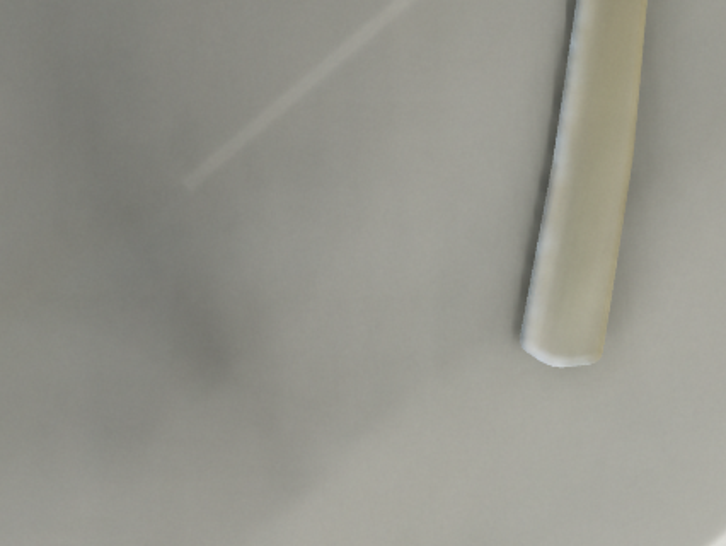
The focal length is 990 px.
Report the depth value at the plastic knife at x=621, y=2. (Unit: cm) Approx. 14.0cm
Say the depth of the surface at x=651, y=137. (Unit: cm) Approx. 14.5cm
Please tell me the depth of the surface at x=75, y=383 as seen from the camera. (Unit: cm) Approx. 14.3cm
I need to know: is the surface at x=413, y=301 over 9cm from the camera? Yep
